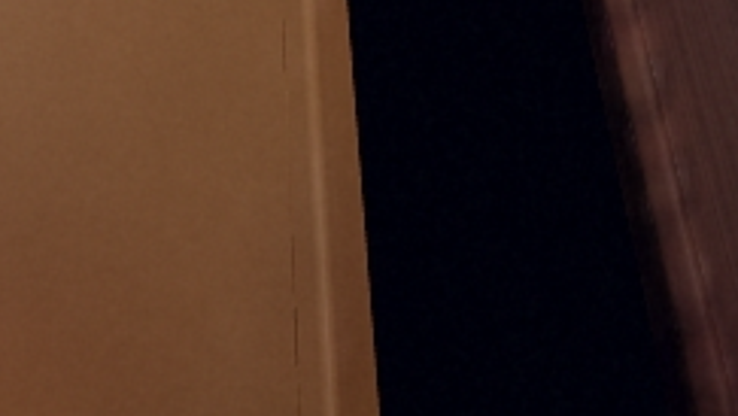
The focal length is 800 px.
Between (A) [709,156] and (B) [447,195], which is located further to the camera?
(B) [447,195]

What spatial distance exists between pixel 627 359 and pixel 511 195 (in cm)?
6.7

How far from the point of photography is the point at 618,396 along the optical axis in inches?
9.20

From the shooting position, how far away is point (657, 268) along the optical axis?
0.15 metres

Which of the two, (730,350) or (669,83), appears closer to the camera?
(730,350)

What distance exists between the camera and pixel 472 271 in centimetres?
27.6

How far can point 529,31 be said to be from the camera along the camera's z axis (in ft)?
0.94

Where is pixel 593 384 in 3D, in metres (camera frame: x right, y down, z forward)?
(0.065, 0.051, 0.239)

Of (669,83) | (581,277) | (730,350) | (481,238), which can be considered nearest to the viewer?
(730,350)

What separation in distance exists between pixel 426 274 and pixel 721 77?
0.12 metres

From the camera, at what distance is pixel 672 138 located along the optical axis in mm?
149

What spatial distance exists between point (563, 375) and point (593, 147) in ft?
0.23

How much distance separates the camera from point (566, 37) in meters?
0.28

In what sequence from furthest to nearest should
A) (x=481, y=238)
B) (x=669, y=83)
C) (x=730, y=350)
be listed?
(x=481, y=238) → (x=669, y=83) → (x=730, y=350)

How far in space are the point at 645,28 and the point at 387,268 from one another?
160 mm

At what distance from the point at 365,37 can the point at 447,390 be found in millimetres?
154

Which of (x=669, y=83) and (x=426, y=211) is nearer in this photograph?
(x=669, y=83)

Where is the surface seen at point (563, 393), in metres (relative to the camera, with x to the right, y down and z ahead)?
(0.057, 0.055, 0.244)

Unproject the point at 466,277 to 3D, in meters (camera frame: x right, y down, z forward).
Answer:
(0.033, 0.024, 0.277)

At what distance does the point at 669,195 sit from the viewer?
0.14 m

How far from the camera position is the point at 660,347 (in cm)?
15.4

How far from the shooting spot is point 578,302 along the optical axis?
0.25m
